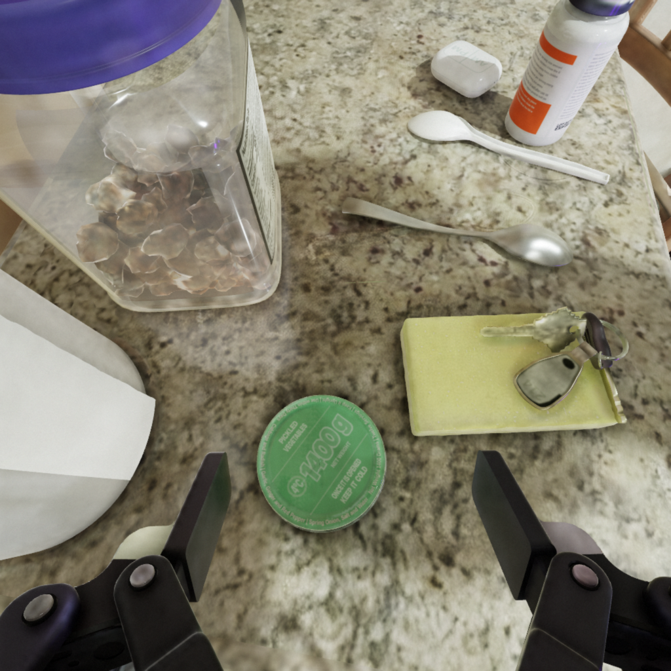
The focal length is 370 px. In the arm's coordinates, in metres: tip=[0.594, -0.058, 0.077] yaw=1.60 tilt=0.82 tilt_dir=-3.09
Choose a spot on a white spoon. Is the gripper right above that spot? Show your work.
White spoon: at (437, 129)
Where the gripper would land: (349, 462)
Offset right in the image ≈ 0.077 m
Offset up in the image ≈ 0.265 m
Image right, in the arm's axes = (cos(yaw), sin(yaw)) = (cos(1.60), sin(1.60)) = (-0.029, 1.000)
Image up, in the arm's axes = (-sin(yaw), cos(yaw)) = (-1.000, -0.029)
Move = offset right · image right + offset up · image up = 0.077 · (-0.029, 1.000) + 0.265 · (-1.000, -0.029) = (-0.267, 0.069) m
Target = tip + move = (0.594, -0.058) + (-0.267, 0.069) = (0.327, 0.011) m
Distance to move = √((-0.267)² + 0.069²) = 0.276 m
Lined up (within 0.02 m)? 0.276 ≥ 0.02, so no
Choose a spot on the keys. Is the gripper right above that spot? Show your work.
Keys: at (561, 373)
Where the gripper would land: (349, 462)
Offset right in the image ≈ 0.116 m
Offset up in the image ≈ 0.046 m
Image right, in the arm's axes = (cos(yaw), sin(yaw)) = (cos(1.60), sin(1.60)) = (-0.029, 1.000)
Image up, in the arm's axes = (-sin(yaw), cos(yaw)) = (-1.000, -0.029)
Move = offset right · image right + offset up · image up = 0.116 · (-0.029, 1.000) + 0.046 · (-1.000, -0.029) = (-0.049, 0.115) m
Target = tip + move = (0.594, -0.058) + (-0.049, 0.115) = (0.545, 0.057) m
Distance to move = √((-0.049)² + 0.115²) = 0.125 m
Lined up (within 0.02 m)? 0.125 ≥ 0.02, so no
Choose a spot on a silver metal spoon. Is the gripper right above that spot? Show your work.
Silver metal spoon: at (533, 246)
Where the gripper would land: (349, 462)
Offset right in the image ≈ 0.129 m
Offset up in the image ≈ 0.143 m
Image right, in the arm's axes = (cos(yaw), sin(yaw)) = (cos(1.60), sin(1.60)) = (-0.029, 1.000)
Image up, in the arm's axes = (-sin(yaw), cos(yaw)) = (-1.000, -0.029)
Move = offset right · image right + offset up · image up = 0.129 · (-0.029, 1.000) + 0.143 · (-1.000, -0.029) = (-0.147, 0.125) m
Target = tip + move = (0.594, -0.058) + (-0.147, 0.125) = (0.447, 0.067) m
Distance to move = √((-0.147)² + 0.125²) = 0.193 m
Lined up (within 0.02 m)? 0.193 ≥ 0.02, so no
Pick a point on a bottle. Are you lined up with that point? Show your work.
Bottle: at (554, 82)
Where the gripper would land: (349, 462)
Offset right in the image ≈ 0.151 m
Offset up in the image ≈ 0.259 m
Image right, in the arm's axes = (cos(yaw), sin(yaw)) = (cos(1.60), sin(1.60)) = (-0.029, 1.000)
Image up, in the arm's axes = (-sin(yaw), cos(yaw)) = (-1.000, -0.029)
Move = offset right · image right + offset up · image up = 0.151 · (-0.029, 1.000) + 0.259 · (-1.000, -0.029) = (-0.263, 0.143) m
Target = tip + move = (0.594, -0.058) + (-0.263, 0.143) = (0.331, 0.085) m
Distance to move = √((-0.263)² + 0.143²) = 0.299 m
Lined up (within 0.02 m)? 0.299 ≥ 0.02, so no
